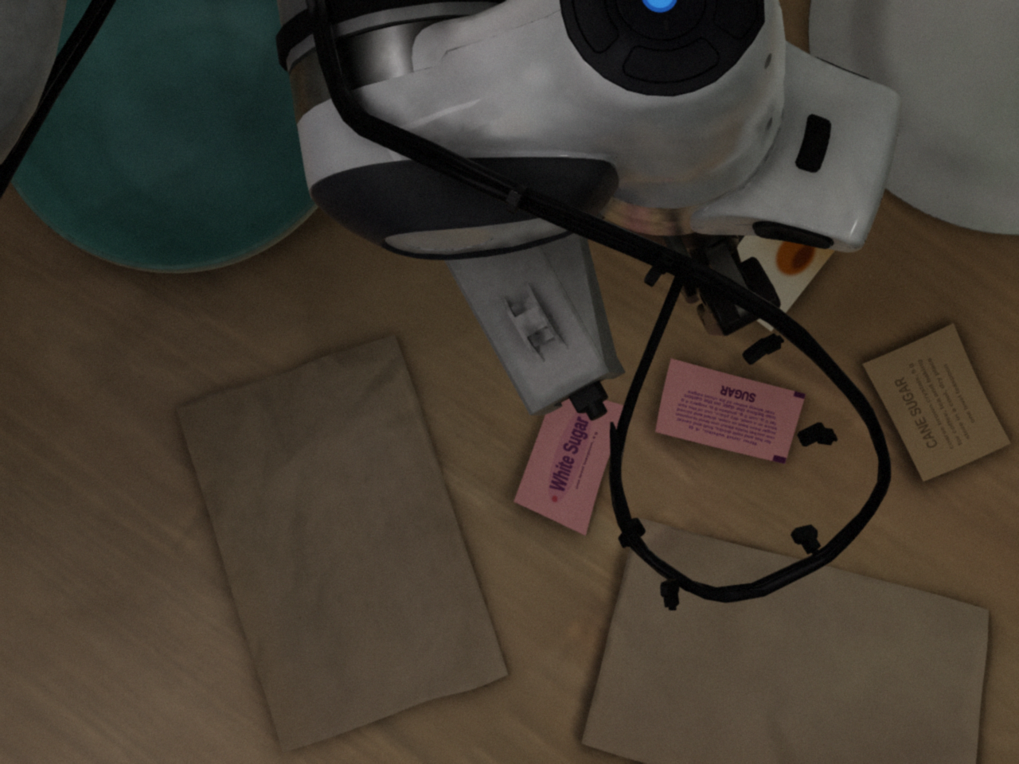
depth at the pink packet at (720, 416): 168 centimetres
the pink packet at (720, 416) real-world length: 6 centimetres
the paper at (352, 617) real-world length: 16 centimetres
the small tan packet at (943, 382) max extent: 6 centimetres
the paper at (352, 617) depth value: 167 centimetres
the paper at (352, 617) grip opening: 11 centimetres
